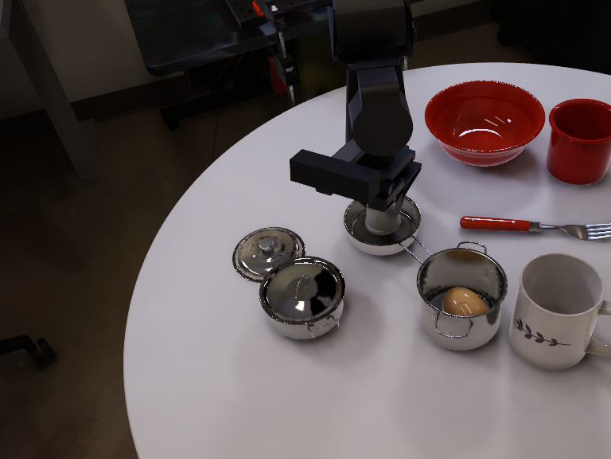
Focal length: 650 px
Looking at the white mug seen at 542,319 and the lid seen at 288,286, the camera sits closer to the white mug.
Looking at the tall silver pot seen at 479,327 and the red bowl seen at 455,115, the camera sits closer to the tall silver pot.
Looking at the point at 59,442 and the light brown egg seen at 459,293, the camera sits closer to the light brown egg seen at 459,293.
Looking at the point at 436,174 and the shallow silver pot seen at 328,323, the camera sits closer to the shallow silver pot seen at 328,323.
